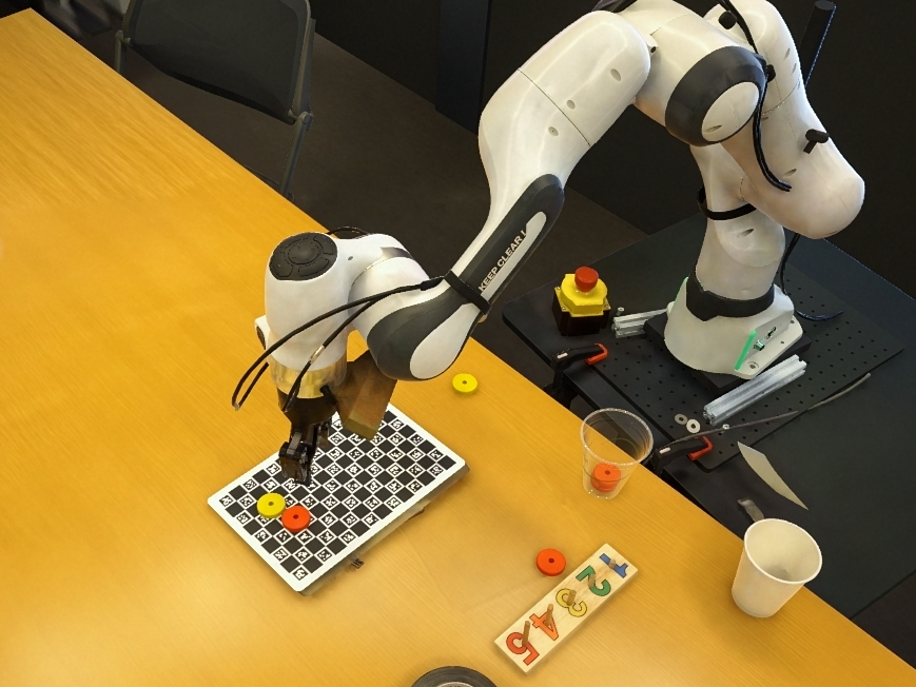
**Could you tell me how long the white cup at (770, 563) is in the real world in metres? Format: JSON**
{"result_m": 0.13}

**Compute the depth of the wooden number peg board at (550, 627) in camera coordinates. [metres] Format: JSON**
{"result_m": 1.16}

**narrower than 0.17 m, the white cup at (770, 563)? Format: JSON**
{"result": true}

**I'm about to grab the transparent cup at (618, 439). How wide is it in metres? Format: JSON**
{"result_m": 0.09}

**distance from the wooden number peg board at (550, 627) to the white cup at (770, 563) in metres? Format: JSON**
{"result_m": 0.30}

